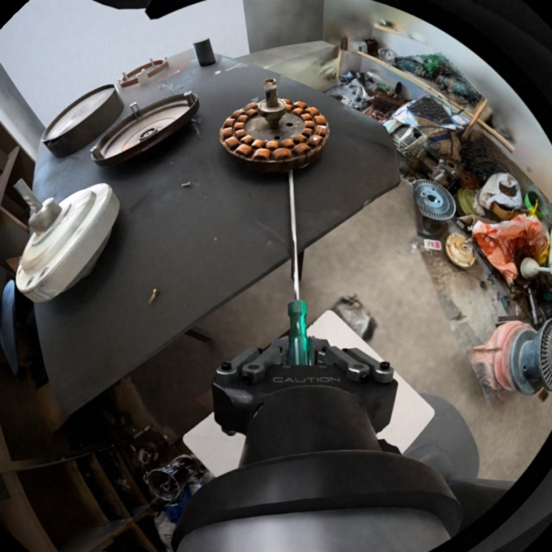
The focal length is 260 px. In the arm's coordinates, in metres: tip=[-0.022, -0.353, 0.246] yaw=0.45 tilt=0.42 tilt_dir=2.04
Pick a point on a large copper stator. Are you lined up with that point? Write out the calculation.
Large copper stator: at (278, 133)
Spot straight below the gripper: (294, 353)
Error right in the picture: about -0.022 m
Error up in the picture: about 0.244 m
Picture right, in the arm's axes = (cos(yaw), sin(yaw)) = (cos(0.45), sin(0.45)) = (0.900, 0.435)
Picture up, in the arm's axes = (-sin(yaw), cos(yaw)) = (-0.435, 0.900)
Move = error right * picture right + error up * picture up = -0.022 * (0.900, 0.435) + 0.244 * (-0.435, 0.900) = (-0.126, 0.210) m
New position = tip + move = (-0.022, -0.353) + (-0.126, 0.210) = (-0.148, -0.143) m
Distance to move = sqrt((-0.126)^2 + 0.210^2) = 0.245 m
Lined up (within 0.02 m)? 0.245 >= 0.02, so no
